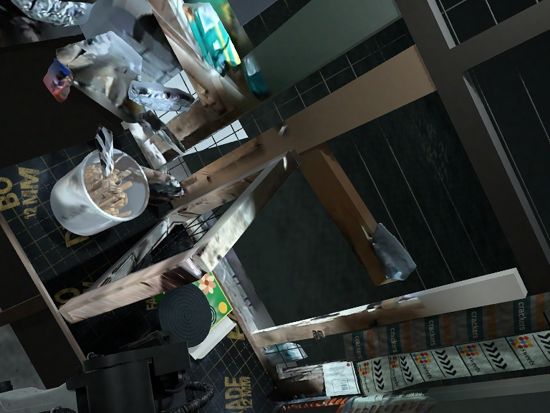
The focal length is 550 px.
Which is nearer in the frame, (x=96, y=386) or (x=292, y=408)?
(x=96, y=386)

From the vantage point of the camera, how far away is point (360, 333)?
39.59 inches

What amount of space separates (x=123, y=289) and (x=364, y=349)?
45.8 cm

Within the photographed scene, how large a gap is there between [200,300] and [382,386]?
389mm

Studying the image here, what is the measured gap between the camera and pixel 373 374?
1.030 metres

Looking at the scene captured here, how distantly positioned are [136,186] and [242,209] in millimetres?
301

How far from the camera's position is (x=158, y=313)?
1.032 metres

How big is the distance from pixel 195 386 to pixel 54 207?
493mm

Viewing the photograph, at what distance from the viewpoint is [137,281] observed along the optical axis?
779 millimetres

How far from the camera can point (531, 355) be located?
829mm

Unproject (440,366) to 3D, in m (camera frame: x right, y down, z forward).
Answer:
(0.276, 0.267, 0.923)

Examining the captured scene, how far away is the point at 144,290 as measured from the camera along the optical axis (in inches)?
30.81

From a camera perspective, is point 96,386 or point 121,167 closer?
point 96,386

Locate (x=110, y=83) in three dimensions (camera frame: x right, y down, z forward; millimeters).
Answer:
(-325, -243, 1093)

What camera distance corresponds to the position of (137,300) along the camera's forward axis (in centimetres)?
80.3

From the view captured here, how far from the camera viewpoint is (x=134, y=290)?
79.4 cm

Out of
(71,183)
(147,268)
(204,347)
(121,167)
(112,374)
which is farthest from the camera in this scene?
(204,347)
